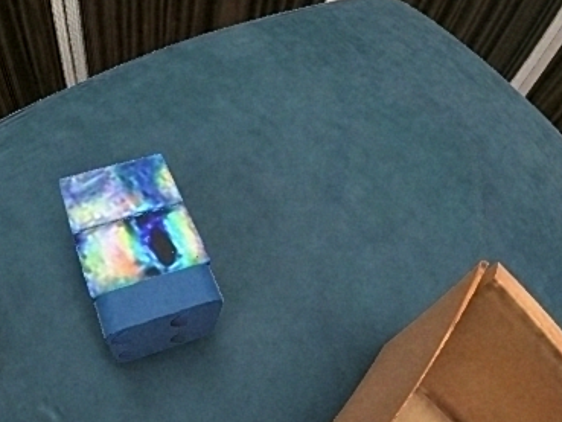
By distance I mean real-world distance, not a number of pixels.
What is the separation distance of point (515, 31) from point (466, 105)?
0.647 metres

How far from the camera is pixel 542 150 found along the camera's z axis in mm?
466

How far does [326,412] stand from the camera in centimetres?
22.9

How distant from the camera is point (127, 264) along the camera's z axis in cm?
18.6

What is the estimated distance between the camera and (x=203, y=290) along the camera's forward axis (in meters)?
0.189

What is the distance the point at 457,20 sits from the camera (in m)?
0.857

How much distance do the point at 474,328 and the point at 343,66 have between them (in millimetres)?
321

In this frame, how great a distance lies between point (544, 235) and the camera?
1.231ft

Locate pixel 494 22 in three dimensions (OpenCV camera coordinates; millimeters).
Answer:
(528, -460, 856)

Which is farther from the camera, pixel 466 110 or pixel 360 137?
pixel 466 110

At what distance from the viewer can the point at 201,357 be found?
229 millimetres

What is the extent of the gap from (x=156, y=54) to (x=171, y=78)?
4.3 cm

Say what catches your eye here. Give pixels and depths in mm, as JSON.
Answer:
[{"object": "blue box", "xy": [143, 239], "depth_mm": 195}]

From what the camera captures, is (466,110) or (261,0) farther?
(261,0)

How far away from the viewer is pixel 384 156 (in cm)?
36.5

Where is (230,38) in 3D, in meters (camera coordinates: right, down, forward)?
(-0.047, -0.184, 0.417)

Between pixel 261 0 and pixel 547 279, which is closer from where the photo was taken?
pixel 547 279

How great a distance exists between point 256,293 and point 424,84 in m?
0.338
